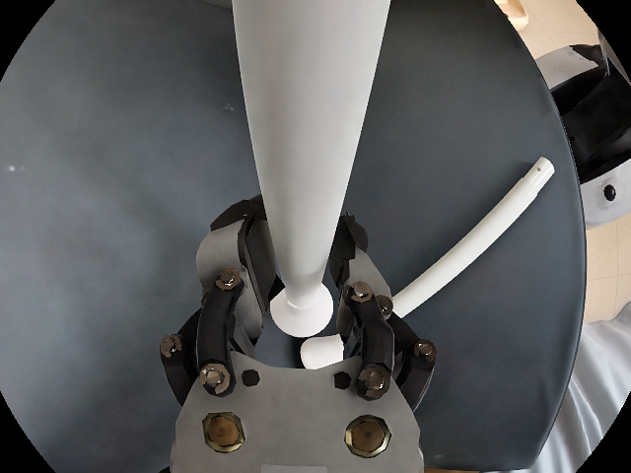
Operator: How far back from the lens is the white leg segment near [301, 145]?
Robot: around 0.044 m
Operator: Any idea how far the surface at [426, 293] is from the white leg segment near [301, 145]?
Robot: around 0.245 m
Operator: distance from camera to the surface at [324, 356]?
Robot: around 0.289 m
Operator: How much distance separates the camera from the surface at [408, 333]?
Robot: around 0.083 m
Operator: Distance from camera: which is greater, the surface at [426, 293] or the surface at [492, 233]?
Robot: the surface at [426, 293]
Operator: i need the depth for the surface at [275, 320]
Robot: around 0.234 m
